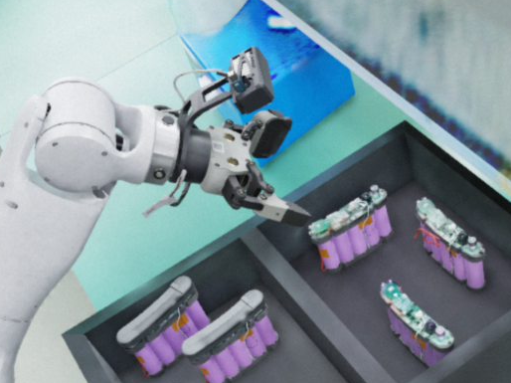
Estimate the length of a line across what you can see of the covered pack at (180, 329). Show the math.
Actual span ≈ 10.8 cm
Edge pixels: (141, 364), (203, 311)
Span in the image = √((203 - 141)² + (364 - 311)²) = 82 px
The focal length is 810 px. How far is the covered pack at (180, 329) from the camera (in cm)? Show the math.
Distance = focal length · actual span / span in the image = 810 · 10.8 / 82 = 106.7 cm
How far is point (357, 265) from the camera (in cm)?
113.3
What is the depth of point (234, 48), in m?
1.487
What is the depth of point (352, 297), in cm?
110.1
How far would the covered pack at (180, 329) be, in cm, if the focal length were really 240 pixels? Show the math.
Distance = focal length · actual span / span in the image = 240 · 10.8 / 82 = 31.6 cm
